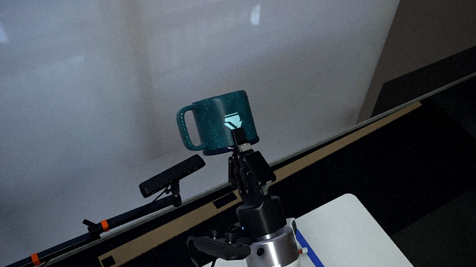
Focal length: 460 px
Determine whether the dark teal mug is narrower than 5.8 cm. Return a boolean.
false
